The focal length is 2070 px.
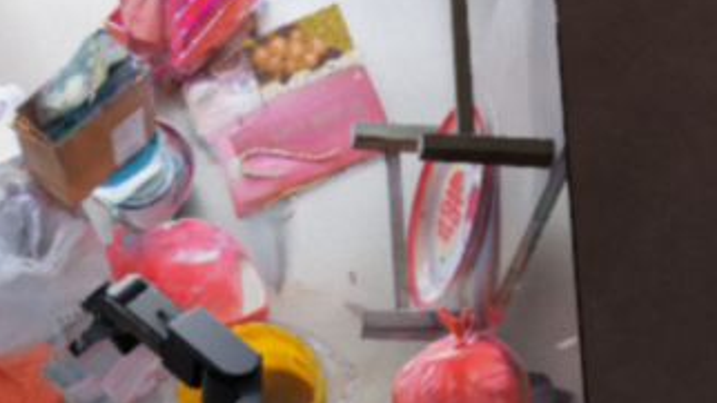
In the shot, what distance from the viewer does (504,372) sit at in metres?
3.557

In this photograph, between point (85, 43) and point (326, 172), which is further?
point (326, 172)

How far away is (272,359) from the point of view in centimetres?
390.2

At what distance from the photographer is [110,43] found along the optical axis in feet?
12.596

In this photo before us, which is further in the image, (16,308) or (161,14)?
(161,14)

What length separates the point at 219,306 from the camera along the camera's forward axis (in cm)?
388.9

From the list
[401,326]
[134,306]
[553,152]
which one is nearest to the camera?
[553,152]

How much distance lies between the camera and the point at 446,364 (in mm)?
3581

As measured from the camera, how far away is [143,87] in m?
3.909

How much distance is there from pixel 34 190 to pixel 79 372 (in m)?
0.363

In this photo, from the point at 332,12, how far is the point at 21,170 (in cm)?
77.1

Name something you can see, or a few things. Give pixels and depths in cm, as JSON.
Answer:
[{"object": "flat pink packet", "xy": [252, 156], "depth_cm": 428.9}, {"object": "clear plastic bag", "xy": [7, 223], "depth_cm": 395.4}]

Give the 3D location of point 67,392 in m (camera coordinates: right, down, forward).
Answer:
(-0.546, 0.360, 3.872)

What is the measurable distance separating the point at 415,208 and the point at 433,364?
1.667ft

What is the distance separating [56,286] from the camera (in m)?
4.014

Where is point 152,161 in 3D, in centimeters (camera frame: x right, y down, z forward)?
(-40.7, -7.9, 408.4)

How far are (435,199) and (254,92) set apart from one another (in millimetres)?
547

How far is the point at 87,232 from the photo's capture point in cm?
398.2
